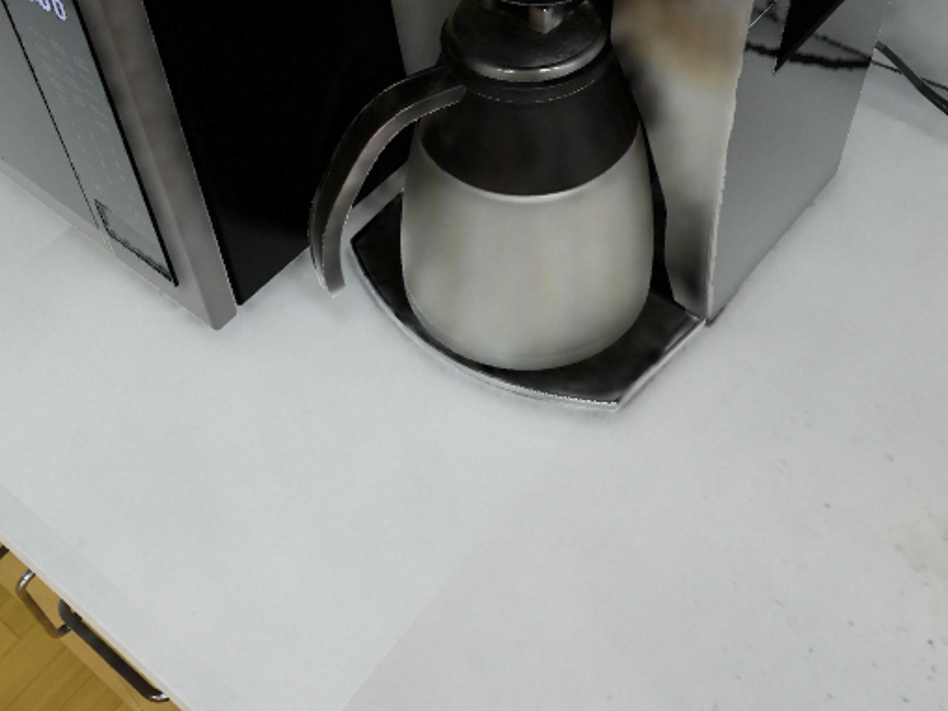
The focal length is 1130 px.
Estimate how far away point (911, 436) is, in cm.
61.3
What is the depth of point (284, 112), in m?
0.63
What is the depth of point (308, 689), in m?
0.56
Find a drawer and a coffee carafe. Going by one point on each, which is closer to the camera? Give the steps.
Drawer: at (140, 682), depth ≈ 69.4 cm
Coffee carafe: at (544, 164), depth ≈ 55.4 cm
Comparison: 55.4 < 69.4
Answer: coffee carafe
